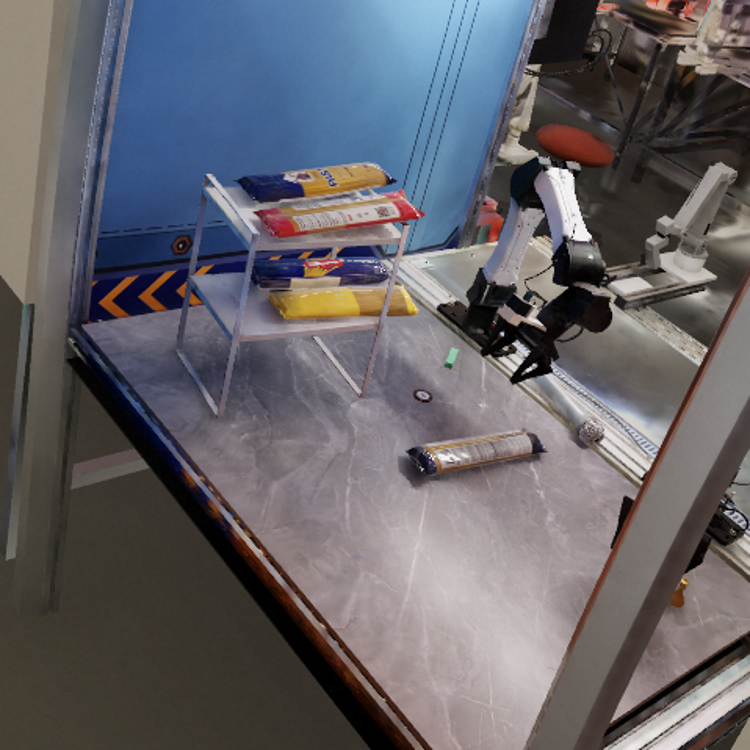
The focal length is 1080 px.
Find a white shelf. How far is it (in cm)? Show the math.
Position in the image: (224, 301)
Endpoints: (186, 287), (384, 321)
Apparent size = √((384 − 186)² + (321 − 287)²) = 201 px
True size ≈ 35.7 cm
Distance from the camera = focal length × true size ÷ apparent size = 1080 × 35.7 ÷ 201 = 191.8 cm
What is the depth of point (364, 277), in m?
2.009
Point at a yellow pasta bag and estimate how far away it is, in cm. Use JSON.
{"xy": [340, 304], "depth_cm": 189.9}
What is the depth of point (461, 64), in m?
2.348
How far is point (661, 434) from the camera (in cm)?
217.6
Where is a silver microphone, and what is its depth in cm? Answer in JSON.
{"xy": [569, 409], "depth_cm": 210.8}
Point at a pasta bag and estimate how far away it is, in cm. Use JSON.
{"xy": [334, 216], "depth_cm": 176.6}
